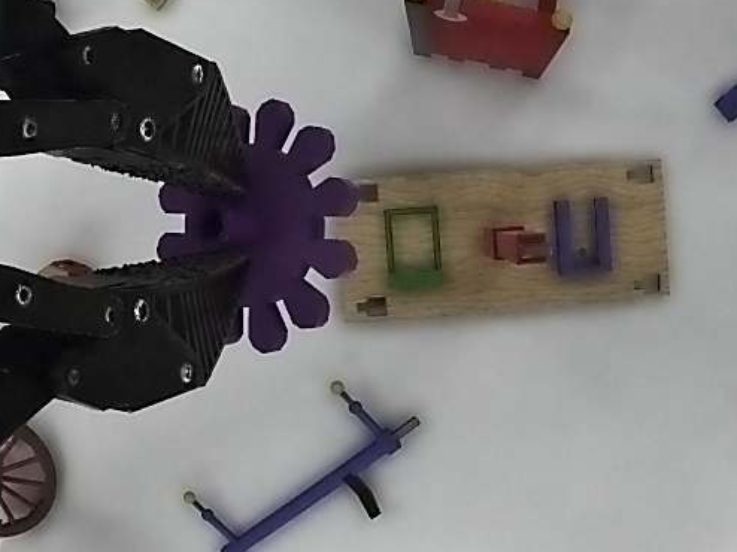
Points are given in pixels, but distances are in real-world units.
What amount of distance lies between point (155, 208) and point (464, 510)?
10.40 inches

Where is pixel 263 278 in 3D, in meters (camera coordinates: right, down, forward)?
(-0.032, 0.001, 0.207)

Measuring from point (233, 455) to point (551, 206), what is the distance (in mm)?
245

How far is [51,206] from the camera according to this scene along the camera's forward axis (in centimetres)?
42.1

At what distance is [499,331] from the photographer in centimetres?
39.6

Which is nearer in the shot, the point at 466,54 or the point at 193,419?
the point at 466,54

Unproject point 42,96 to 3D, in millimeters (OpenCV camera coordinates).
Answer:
(-58, -30, 110)

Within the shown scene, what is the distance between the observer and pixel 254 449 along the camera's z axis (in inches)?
16.47

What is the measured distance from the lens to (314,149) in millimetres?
197

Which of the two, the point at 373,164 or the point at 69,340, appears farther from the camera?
the point at 373,164

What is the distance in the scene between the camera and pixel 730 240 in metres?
0.376

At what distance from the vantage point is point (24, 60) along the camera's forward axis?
104mm

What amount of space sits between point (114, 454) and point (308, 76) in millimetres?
273

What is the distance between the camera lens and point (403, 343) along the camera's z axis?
402mm

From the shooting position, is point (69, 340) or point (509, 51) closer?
point (69, 340)

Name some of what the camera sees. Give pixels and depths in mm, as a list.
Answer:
- deck (546, 248): 251 mm
- purple toy wheel (287, 190): 202 mm

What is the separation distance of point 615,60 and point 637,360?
0.589 feet

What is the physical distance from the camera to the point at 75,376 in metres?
0.115
